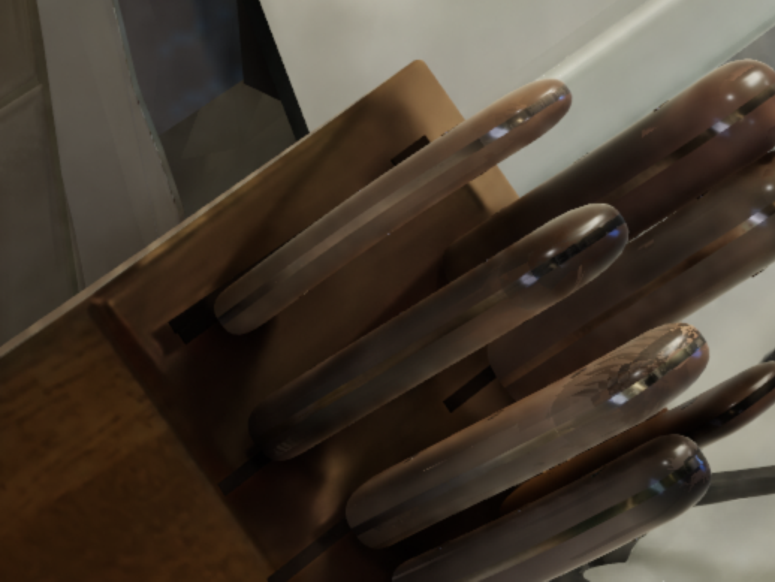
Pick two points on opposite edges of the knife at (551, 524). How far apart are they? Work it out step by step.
Actual size ≈ 1.8 cm
Endpoints: (538, 498), (573, 568)
Apparent size = sqrt((573 - 538)^2 + (568 - 498)^2) = 78 px
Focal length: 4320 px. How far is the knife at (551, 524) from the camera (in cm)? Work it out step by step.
Depth = focal length * actual size / apparent size = 4320 * 1.8 / 78 = 99.7 cm
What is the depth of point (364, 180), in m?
1.037
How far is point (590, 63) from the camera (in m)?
1.234
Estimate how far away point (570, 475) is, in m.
0.997
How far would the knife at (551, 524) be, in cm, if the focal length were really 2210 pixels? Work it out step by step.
Depth = focal length * actual size / apparent size = 2210 * 1.8 / 78 = 51.0 cm
